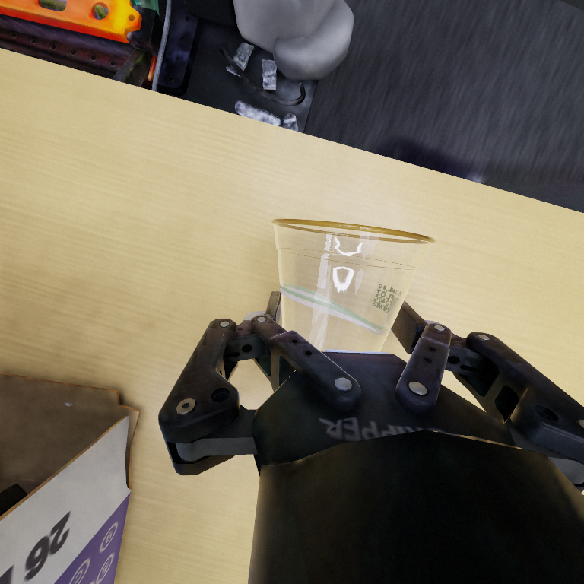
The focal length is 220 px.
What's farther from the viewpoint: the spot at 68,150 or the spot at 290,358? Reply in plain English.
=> The more distant is the spot at 68,150.
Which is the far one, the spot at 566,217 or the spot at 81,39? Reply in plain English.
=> It's the spot at 81,39.
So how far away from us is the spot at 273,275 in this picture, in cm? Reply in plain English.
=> About 18.0 cm.
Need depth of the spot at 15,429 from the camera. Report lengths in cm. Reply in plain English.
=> Approximately 17.7 cm.
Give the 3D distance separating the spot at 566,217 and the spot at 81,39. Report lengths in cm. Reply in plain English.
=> That's roughly 53.8 cm.
